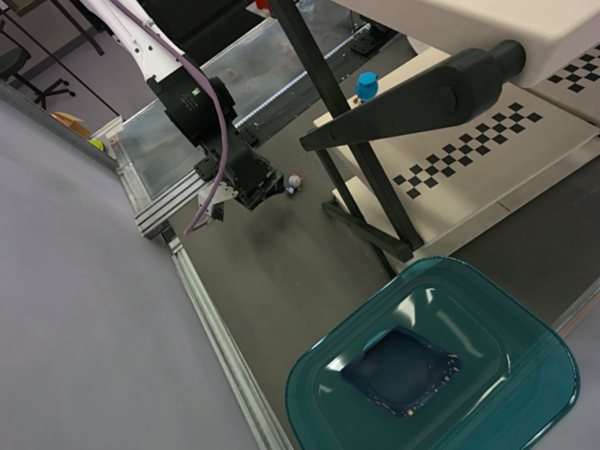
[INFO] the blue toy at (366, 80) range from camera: 31 cm
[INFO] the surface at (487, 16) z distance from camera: 9 cm
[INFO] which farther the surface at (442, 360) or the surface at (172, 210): The surface at (172, 210)
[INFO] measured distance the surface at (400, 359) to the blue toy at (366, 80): 43 cm
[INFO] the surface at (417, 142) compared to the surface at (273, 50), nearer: The surface at (417, 142)
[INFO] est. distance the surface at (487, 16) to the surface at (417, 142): 24 cm
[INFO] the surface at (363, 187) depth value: 53 cm
